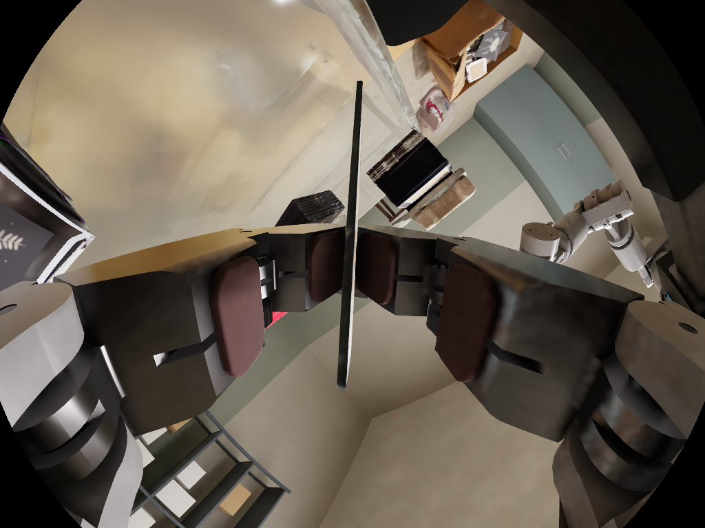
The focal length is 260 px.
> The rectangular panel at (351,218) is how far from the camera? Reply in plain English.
Seen from the camera, the rectangular panel at (351,218) lies at a depth of 11.0 cm.
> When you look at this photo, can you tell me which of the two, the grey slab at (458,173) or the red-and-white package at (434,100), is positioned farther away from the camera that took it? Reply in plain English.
As for the grey slab at (458,173) and the red-and-white package at (434,100), the farther away is the red-and-white package.
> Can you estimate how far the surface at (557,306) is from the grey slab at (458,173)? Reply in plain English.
The surface at (557,306) lies at a distance from the grey slab at (458,173) of about 68.4 cm.
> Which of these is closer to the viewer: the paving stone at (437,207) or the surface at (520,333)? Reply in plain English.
The paving stone at (437,207) and the surface at (520,333) differ in depth, and the closer of them is the surface at (520,333).
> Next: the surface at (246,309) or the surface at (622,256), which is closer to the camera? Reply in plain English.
Looking at the surface at (246,309) and the surface at (622,256), the camera sits closer to the surface at (246,309).
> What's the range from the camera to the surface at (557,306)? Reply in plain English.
From the lens, the surface at (557,306) is about 3.9 cm away.
